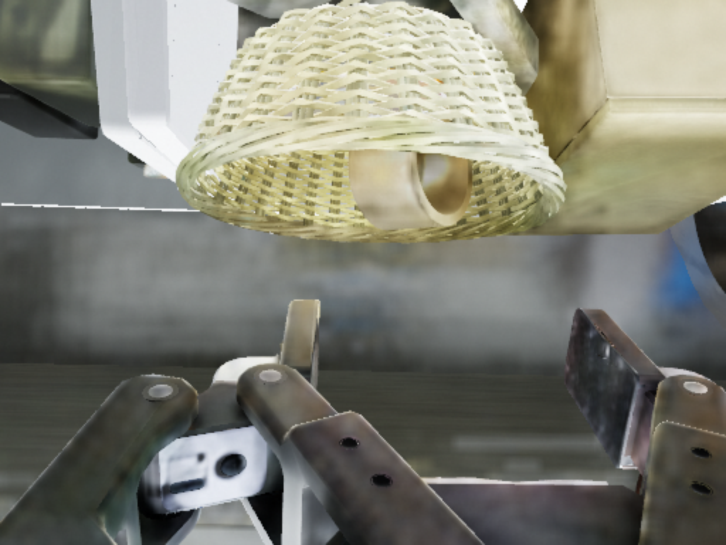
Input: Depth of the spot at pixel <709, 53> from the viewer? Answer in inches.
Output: 9.5 inches from the camera.
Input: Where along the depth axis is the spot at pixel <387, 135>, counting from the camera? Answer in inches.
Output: The camera is 7.7 inches from the spot at pixel <387, 135>.
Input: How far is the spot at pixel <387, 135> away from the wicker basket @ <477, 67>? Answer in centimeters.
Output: roughly 5.6 centimeters
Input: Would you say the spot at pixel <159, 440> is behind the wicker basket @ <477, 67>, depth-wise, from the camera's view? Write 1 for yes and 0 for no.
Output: 0
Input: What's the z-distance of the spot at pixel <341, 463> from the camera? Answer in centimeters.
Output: Roughly 8.7 centimeters.
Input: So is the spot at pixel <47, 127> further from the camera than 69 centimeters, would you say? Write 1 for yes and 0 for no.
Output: 0
